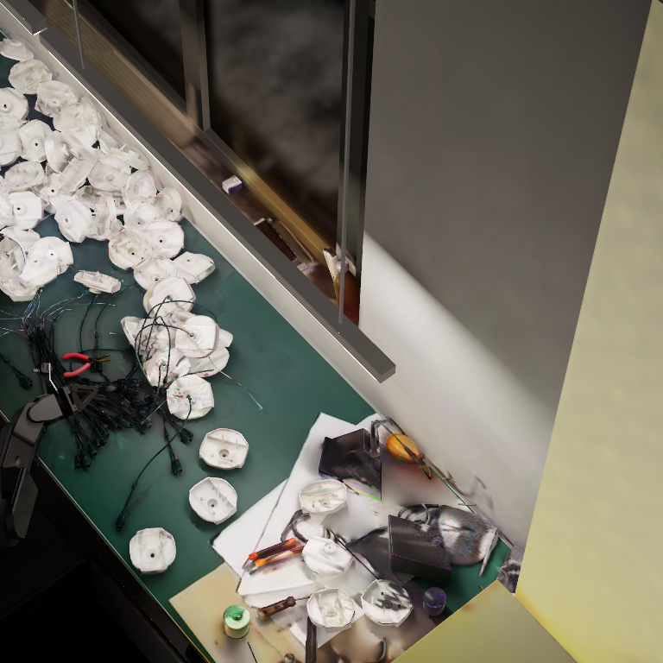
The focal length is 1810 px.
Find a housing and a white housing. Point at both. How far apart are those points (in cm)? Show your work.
Housing: pixel (400, 600), depth ≈ 408.9 cm
White housing: pixel (158, 536), depth ≈ 417.8 cm
Difference in the image plane ≈ 57.4 cm
Depth difference = 417.8 - 408.9 = 8.9 cm
Total distance = sqrt(difference in the image plane^2 + depth difference^2) = sqrt(57.4^2 + 8.9^2) = 58.1 cm
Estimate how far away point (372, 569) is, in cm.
415.3
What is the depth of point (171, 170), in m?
3.935
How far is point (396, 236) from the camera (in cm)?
379.4
